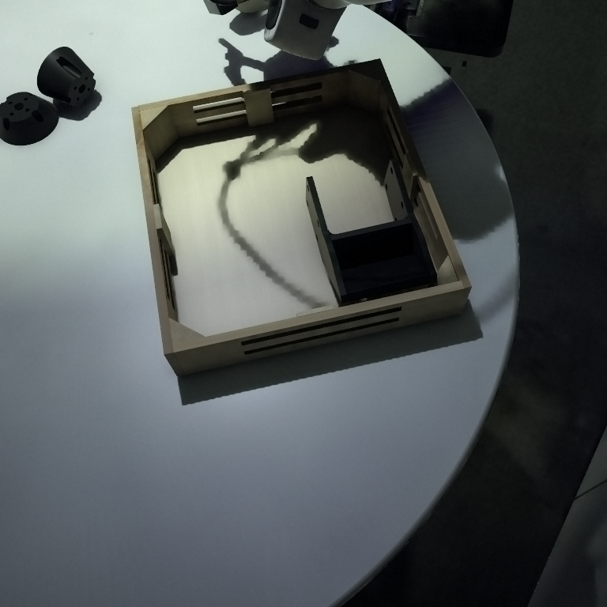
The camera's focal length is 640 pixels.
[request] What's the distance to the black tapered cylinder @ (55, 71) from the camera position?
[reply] 72.3 cm
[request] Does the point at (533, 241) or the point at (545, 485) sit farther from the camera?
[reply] the point at (533, 241)
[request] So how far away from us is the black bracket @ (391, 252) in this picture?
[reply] 61.9 cm
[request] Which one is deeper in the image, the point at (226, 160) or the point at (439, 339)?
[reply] the point at (226, 160)
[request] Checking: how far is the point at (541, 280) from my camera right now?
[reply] 183.8 cm
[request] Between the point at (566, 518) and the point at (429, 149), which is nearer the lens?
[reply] the point at (429, 149)
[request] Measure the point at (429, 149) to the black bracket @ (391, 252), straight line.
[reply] 16.2 cm
